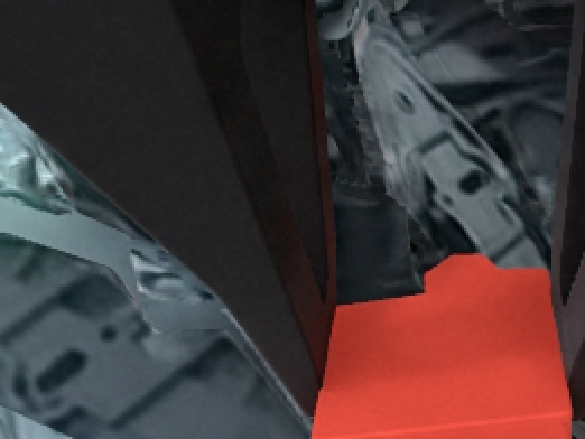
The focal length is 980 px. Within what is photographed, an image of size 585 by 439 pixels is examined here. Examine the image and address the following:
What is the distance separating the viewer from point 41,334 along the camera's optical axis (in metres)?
0.230

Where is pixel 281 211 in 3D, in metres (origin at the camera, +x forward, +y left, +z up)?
(0.096, 0.001, 0.001)

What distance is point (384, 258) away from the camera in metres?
0.222

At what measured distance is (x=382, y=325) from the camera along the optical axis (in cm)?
12.7

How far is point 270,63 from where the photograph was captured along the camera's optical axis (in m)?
0.118

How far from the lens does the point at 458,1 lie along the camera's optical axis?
30.2 centimetres

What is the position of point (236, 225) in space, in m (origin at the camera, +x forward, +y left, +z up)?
(0.087, 0.005, -0.001)

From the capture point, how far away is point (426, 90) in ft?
0.908

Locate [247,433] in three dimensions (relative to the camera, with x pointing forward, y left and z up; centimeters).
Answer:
(21.4, 1.0, -4.7)

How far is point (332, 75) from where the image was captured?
0.856 ft

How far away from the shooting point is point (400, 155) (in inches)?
10.05

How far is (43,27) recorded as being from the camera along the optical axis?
0.068 metres
